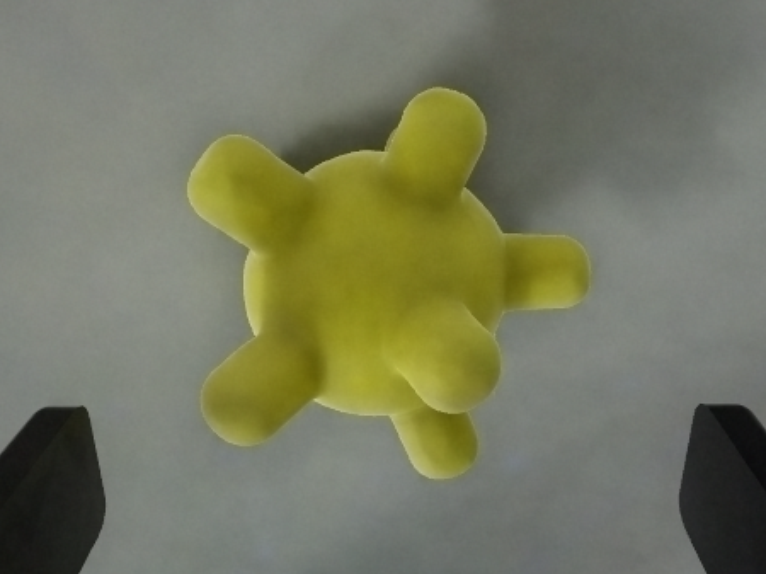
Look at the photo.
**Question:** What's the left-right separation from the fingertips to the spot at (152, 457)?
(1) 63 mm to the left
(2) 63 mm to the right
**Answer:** 1

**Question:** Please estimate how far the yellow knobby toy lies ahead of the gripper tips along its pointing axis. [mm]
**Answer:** 7 mm

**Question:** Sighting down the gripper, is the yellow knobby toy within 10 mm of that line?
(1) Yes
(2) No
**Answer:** 2

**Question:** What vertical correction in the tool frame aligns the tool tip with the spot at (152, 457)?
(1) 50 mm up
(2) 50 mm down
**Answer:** 2

